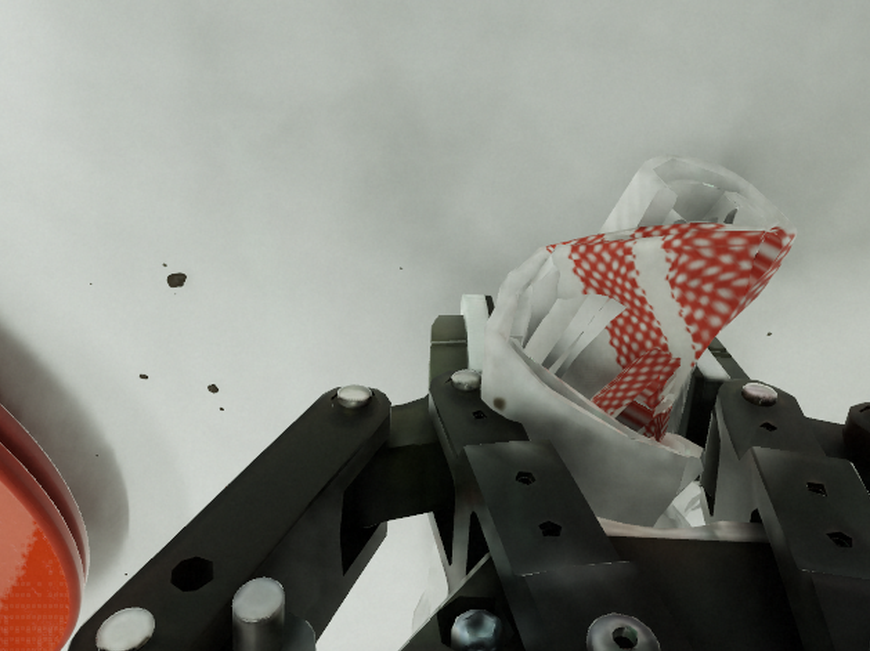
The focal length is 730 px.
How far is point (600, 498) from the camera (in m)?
0.112
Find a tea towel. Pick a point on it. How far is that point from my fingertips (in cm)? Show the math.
Where the fingertips would meet: pixel (559, 335), depth ≈ 16.7 cm
Tea towel: pixel (704, 256), depth ≈ 10.2 cm
Forward = object depth - fingertip depth = 10.2 - 16.7 = -6.5 cm
Right of the fingertips ≈ 0.8 cm
Down from the fingertips ≈ -1.9 cm
Straight-line distance = √(forward² + right² + down²) = √((-6.5)² + 0.8² + (-1.9)²) = 6.8 cm
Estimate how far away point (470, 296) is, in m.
0.159
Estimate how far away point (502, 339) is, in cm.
10.9
